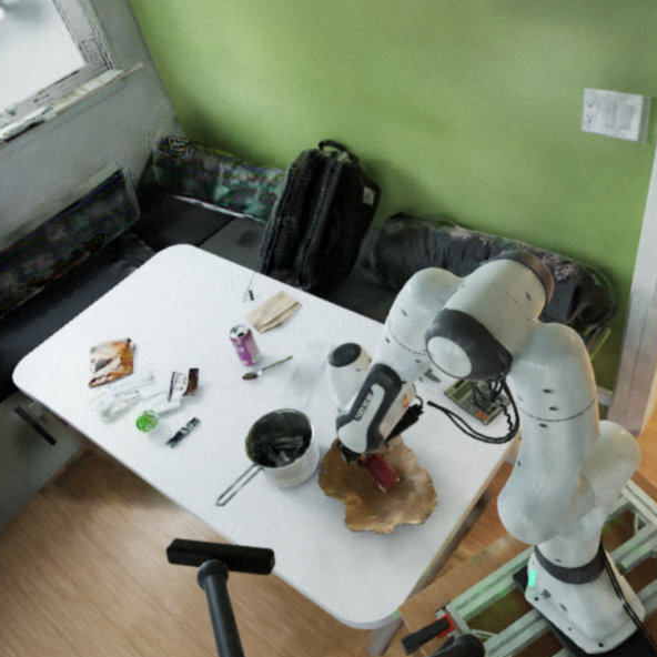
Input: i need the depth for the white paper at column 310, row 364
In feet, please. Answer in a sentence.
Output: The white paper at column 310, row 364 lies at roughly 6.1 ft from the camera.
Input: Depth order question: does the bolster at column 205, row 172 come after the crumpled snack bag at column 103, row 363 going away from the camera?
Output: yes
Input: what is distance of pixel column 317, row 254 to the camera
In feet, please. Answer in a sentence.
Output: The distance from the camera to pixel column 317, row 254 is 7.3 ft.
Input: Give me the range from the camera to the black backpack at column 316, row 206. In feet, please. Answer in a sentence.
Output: The black backpack at column 316, row 206 lies at roughly 7.4 ft from the camera.
